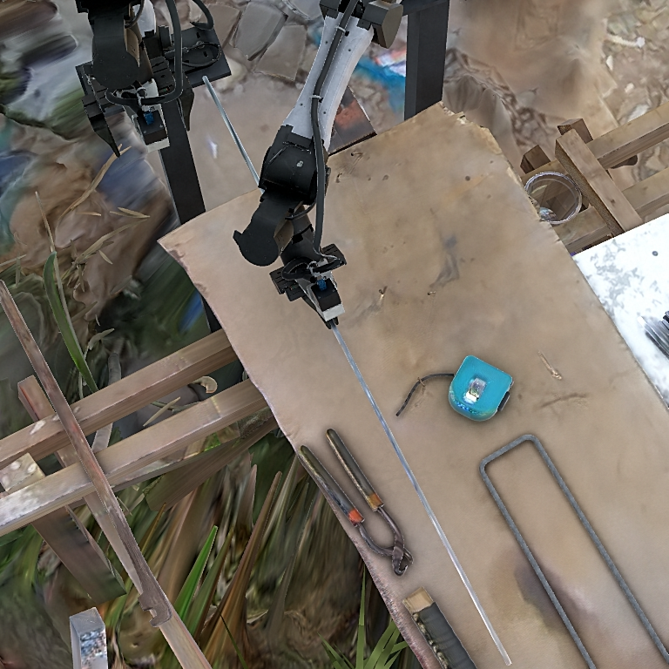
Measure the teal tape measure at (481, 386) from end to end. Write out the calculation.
Actual size ≈ 8.2 cm
Endpoints: (466, 417), (492, 365)
Apparent size = √((492 - 466)² + (417 - 365)²) = 58 px
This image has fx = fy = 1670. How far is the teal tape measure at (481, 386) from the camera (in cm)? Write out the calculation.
Depth = focal length × actual size / apparent size = 1670 × 8.2 / 58 = 236.1 cm
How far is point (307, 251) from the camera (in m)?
2.266
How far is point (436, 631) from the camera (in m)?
2.251
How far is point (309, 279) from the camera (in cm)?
219.9
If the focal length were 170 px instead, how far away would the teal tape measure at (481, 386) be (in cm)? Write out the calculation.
Depth = focal length × actual size / apparent size = 170 × 8.2 / 58 = 24.0 cm
